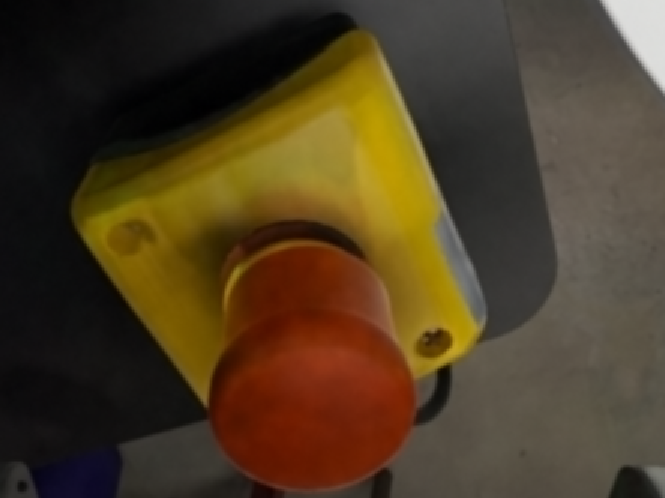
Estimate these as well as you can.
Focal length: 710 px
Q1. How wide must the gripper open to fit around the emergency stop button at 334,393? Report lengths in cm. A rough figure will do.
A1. 3 centimetres

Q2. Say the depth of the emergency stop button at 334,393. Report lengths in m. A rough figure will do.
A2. 0.12 metres

